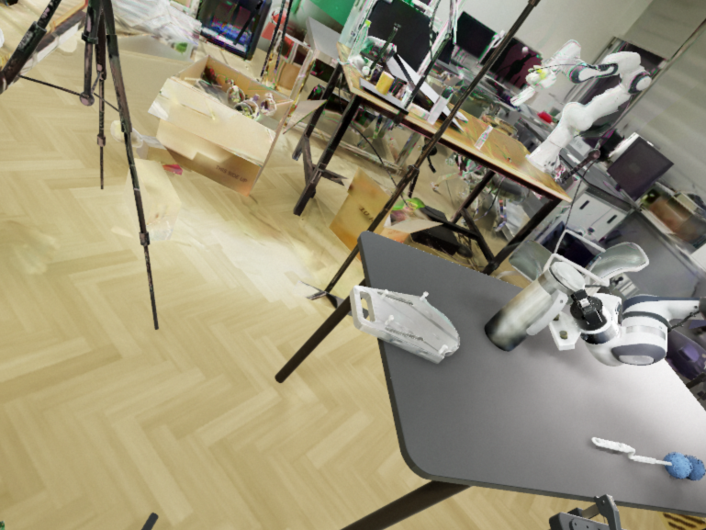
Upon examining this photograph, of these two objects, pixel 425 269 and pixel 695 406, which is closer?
pixel 425 269

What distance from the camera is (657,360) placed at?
3.539 feet

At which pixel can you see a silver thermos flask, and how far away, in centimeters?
[532, 310], 105.9 centimeters

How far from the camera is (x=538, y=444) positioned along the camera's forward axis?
36.69 inches

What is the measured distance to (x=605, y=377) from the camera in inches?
51.49

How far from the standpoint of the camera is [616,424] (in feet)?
3.75

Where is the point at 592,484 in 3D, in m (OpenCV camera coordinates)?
(0.504, 0.461, 0.924)

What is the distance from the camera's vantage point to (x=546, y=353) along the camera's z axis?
1.24 m

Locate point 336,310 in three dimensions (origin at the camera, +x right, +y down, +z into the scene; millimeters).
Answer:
(-49, 150, 1405)

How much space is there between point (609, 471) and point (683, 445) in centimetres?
43.4

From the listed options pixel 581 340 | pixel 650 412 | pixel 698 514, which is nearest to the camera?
pixel 698 514

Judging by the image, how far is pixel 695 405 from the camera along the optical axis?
1477 mm

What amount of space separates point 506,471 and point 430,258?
63.3 centimetres

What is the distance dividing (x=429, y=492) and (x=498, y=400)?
263mm

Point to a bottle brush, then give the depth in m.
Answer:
(696, 467), 1.077 m

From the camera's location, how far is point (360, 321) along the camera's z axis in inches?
35.56

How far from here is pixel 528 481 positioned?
0.84 meters

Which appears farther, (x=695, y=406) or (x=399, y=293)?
(x=695, y=406)

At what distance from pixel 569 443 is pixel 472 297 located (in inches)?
17.15
